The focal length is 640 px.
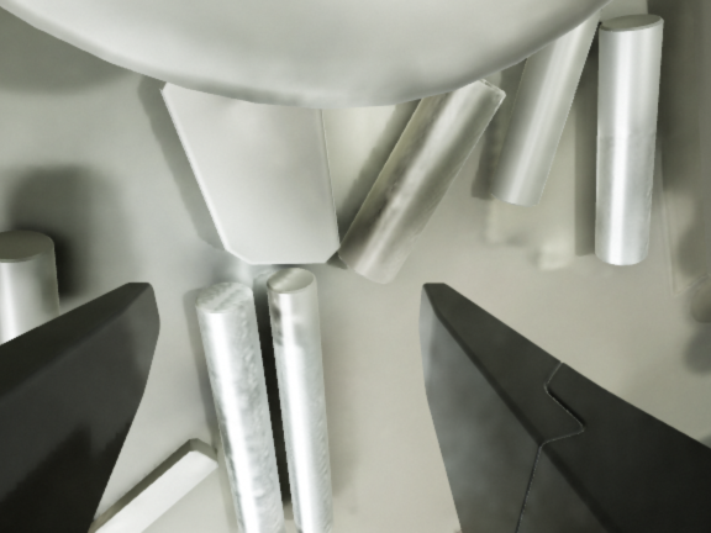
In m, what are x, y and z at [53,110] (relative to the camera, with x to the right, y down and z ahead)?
(-0.137, -0.071, 0.289)

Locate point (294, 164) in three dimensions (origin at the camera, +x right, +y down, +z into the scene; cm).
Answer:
(-2.8, -4.6, 28.9)

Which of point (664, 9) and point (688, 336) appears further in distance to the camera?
point (688, 336)

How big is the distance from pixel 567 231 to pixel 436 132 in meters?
0.125

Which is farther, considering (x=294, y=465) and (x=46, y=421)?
(x=294, y=465)

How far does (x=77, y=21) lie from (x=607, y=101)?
11.41 inches

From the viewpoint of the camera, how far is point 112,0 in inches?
3.49

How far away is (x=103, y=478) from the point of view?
0.309 feet

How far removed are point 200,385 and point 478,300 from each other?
173mm

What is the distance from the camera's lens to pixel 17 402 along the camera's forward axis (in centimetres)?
7.2

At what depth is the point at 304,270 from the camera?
1.141ft

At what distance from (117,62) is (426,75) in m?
0.048

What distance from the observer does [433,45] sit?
0.331 feet

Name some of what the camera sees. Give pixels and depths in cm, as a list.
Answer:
- flat steel bar (141, 505): 39.8 cm
- silver metal rods (241, 423): 35.9 cm

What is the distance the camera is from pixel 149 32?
92mm

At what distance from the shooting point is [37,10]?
0.291 ft

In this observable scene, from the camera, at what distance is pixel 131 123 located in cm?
29.9
